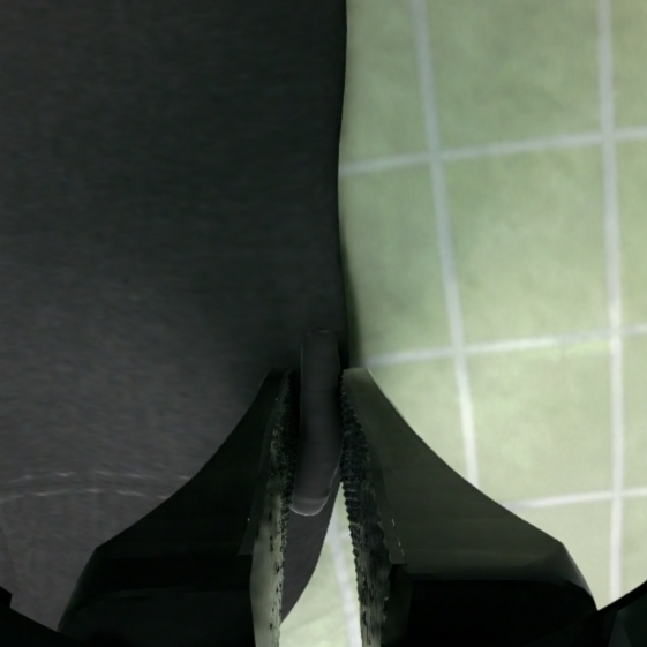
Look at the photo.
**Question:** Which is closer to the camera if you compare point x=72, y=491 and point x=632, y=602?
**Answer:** point x=632, y=602

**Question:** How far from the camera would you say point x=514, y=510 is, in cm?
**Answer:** roughly 15.1 centimeters

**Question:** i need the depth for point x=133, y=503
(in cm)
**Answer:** roughly 14.2 centimeters

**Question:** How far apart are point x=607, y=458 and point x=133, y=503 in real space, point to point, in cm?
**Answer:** roughly 12.4 centimeters

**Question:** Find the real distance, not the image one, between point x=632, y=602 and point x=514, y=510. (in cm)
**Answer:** roughly 15.0 centimeters

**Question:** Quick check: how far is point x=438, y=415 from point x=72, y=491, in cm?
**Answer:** roughly 9.7 centimeters

